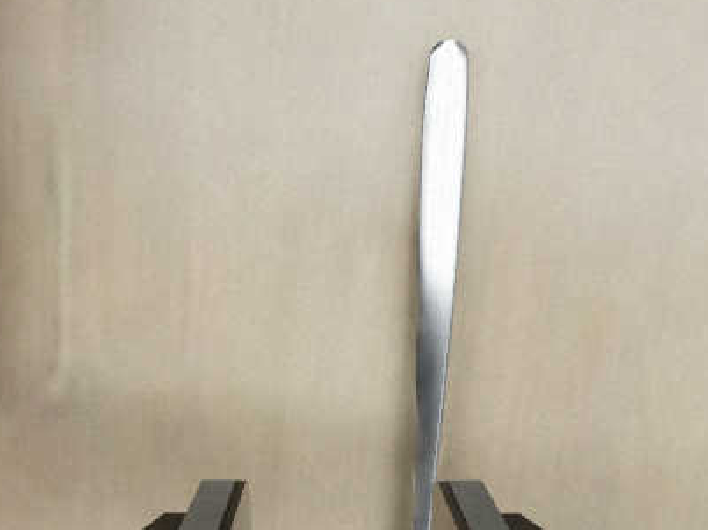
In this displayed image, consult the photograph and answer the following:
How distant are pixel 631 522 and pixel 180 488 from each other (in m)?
0.106

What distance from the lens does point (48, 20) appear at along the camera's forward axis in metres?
0.141

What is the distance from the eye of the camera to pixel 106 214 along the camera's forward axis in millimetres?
148

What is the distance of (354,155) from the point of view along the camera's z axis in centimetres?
14.6

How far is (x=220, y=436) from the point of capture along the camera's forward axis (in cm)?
15.5

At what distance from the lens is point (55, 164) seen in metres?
0.146

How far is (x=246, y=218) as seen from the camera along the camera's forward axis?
0.148 metres

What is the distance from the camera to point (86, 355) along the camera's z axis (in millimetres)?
153

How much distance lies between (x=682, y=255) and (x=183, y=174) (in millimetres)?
108

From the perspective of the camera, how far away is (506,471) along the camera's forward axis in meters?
0.157

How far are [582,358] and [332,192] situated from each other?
66mm

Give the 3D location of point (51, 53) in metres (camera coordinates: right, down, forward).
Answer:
(-0.063, -0.044, 0.142)

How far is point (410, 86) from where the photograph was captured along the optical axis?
14.3cm

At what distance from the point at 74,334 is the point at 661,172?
132 millimetres

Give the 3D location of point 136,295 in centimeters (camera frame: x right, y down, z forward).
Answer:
(-4.9, 0.7, 15.0)

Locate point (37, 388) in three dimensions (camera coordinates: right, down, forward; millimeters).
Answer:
(-73, 29, 154)

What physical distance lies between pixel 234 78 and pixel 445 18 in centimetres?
4.5

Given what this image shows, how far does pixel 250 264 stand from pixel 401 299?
1.34 inches
